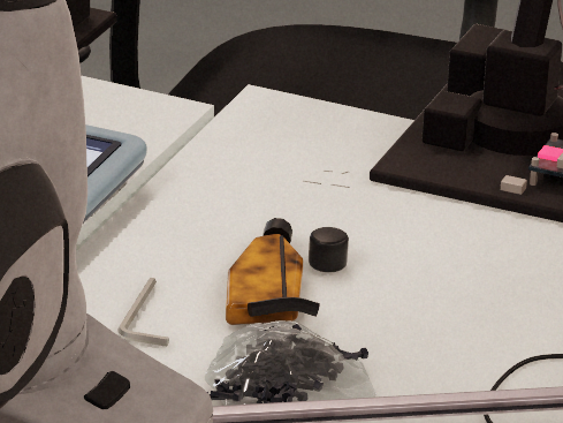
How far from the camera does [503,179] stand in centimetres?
221.5

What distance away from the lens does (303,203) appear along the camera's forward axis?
2206 millimetres

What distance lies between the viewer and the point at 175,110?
234.1cm

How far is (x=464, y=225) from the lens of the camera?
2.185 meters

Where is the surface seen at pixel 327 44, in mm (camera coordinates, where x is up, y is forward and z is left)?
(171, 3061, -47)

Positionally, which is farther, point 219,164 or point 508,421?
point 219,164

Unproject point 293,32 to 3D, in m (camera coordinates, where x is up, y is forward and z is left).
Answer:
(0.184, 3.084, -0.012)

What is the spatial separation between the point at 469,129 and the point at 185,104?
0.234m

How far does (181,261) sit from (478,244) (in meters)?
0.218

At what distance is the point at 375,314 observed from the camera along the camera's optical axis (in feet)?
6.761

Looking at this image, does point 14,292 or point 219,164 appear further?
point 219,164

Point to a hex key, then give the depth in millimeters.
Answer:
[150, 285], 2072 millimeters

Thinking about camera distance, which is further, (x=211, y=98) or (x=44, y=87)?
(x=211, y=98)

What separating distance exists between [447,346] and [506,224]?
0.629ft

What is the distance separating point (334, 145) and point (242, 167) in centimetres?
8.3

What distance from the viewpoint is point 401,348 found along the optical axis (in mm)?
2019

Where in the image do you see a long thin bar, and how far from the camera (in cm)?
[482,405], 189.1 cm

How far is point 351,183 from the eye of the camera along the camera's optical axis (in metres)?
2.238

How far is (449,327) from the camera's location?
204.8 cm
